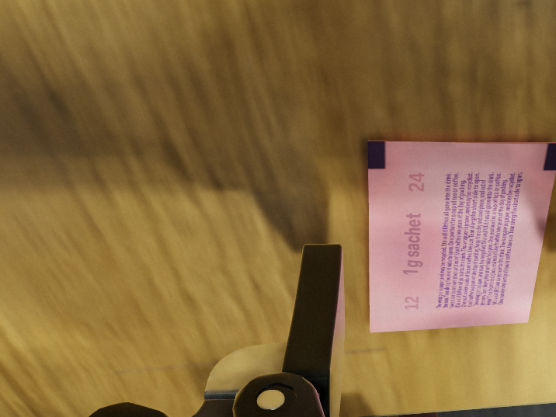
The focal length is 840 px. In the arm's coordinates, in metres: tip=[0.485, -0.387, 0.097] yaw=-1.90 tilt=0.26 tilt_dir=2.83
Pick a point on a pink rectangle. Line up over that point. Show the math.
Pink rectangle: pixel (441, 267)
Where the gripper would land: (457, 254)
Error right in the picture ≈ -0.003 m
Error up in the picture ≈ -0.004 m
Picture right, in the arm's axes = (cos(yaw), sin(yaw)) = (cos(-1.90), sin(-1.90)) = (-0.323, -0.946)
Picture up, in the arm's axes = (-sin(yaw), cos(yaw)) = (0.946, -0.323)
Move = error right × picture right + error up × picture up = -0.003 × (-0.323, -0.946) + (-0.004) × (0.946, -0.323) = (-0.003, 0.004) m
Goal = tip + move = (0.485, -0.387) + (-0.003, 0.004) = (0.482, -0.383) m
Length of the move = √((-0.003)² + 0.004²) = 0.005 m
Already lined up (within 0.02 m)? 0.005 < 0.02, so yes
